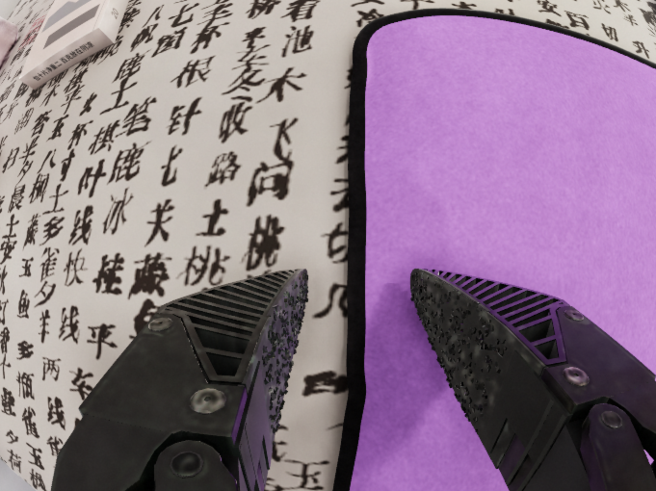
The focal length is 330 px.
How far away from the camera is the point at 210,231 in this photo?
13.6 centimetres

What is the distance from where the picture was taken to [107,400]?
0.119 ft

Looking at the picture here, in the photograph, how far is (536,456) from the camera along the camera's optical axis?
0.132 ft

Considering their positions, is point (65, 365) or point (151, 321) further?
point (65, 365)

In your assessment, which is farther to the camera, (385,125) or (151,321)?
(385,125)

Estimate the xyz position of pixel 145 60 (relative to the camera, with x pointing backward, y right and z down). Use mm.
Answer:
(-160, -110, -115)

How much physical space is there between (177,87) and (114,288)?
0.110m

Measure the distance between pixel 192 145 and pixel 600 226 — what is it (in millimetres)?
195

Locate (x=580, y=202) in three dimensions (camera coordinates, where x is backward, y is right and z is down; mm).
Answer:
(-118, 113, -20)

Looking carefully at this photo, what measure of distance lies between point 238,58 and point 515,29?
0.498 feet

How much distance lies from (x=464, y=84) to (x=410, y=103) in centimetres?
3.0

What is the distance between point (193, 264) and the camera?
13.5 cm

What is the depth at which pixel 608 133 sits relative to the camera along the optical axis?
12.1 centimetres

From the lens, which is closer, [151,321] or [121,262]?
[151,321]

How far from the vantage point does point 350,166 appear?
0.428ft

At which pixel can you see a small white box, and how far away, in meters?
(86, 10), 0.155 meters

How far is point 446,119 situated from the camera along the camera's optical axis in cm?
13.0

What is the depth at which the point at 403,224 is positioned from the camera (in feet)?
0.409
